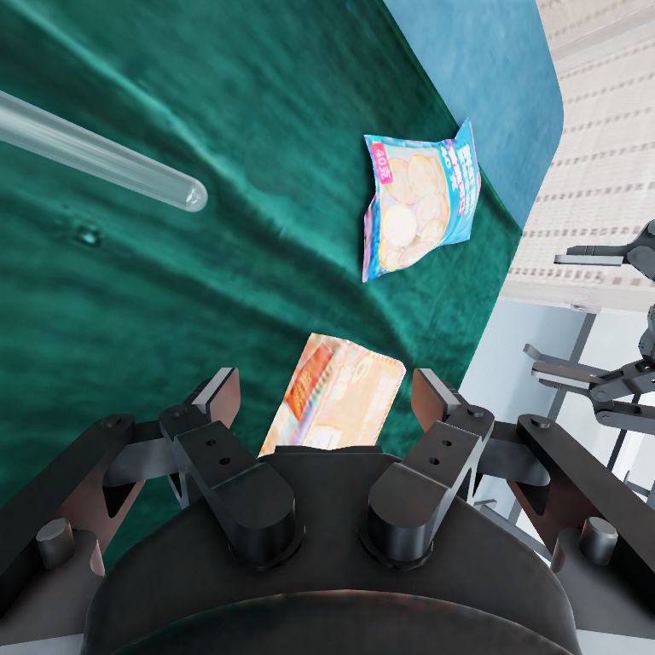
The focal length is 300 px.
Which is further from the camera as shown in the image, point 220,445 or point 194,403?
point 194,403

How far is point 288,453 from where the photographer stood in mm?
83

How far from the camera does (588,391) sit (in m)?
0.231

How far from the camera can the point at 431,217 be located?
25.8 centimetres

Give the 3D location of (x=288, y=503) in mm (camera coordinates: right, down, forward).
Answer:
(-7, 33, 56)

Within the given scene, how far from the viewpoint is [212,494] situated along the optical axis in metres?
0.061

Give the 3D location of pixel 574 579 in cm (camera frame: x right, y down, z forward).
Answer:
(4.8, 4.9, 5.8)

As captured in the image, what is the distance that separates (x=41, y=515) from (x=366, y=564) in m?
0.067

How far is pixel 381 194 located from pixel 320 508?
24.8cm

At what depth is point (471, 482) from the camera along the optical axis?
8.3 centimetres

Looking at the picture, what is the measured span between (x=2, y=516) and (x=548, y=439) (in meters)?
0.135

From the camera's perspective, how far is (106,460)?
81 mm

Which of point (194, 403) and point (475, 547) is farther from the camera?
point (194, 403)

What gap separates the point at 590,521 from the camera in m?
0.062

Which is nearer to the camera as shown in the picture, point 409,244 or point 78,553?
point 78,553

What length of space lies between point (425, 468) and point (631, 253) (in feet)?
0.770

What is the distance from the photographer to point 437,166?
0.266 m

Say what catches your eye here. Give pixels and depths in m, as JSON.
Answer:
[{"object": "blue snack bag", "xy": [419, 204], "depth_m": 0.254}, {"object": "glass tube", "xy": [108, 165], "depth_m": 0.149}]
